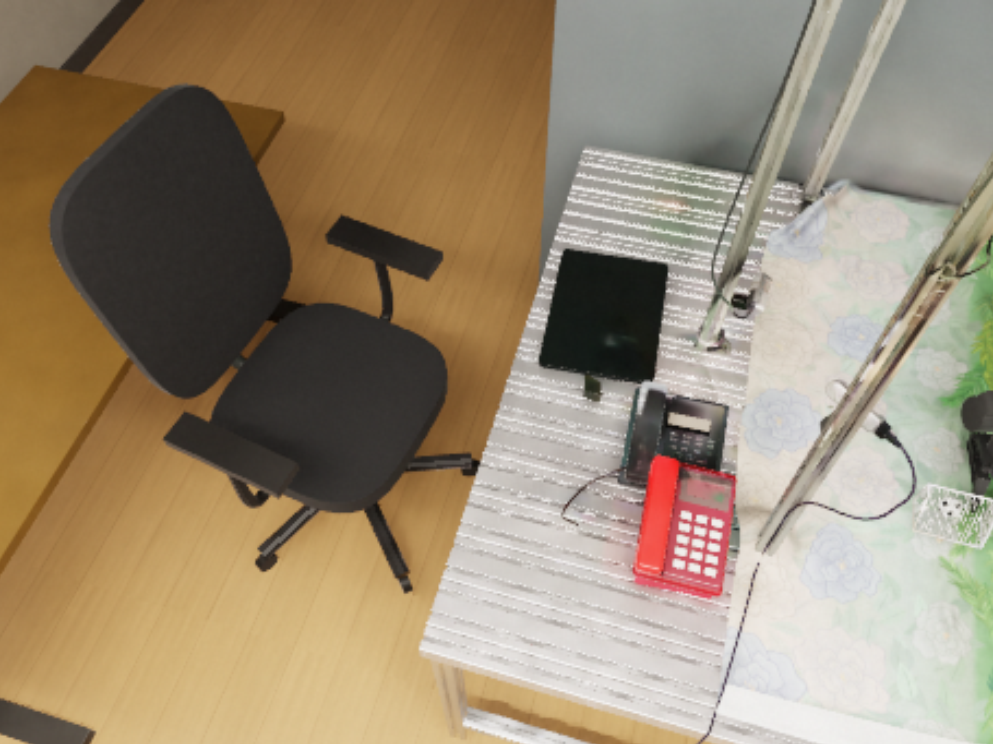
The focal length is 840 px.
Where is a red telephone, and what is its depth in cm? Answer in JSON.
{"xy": [690, 555], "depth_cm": 131.1}
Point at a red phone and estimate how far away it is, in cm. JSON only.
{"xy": [655, 529], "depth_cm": 130.6}
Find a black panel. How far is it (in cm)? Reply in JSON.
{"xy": [614, 334], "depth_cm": 161.9}
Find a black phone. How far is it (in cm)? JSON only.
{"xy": [653, 398], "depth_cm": 145.1}
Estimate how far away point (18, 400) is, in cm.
160.3
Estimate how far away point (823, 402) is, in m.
1.540
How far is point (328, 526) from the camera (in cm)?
223.8
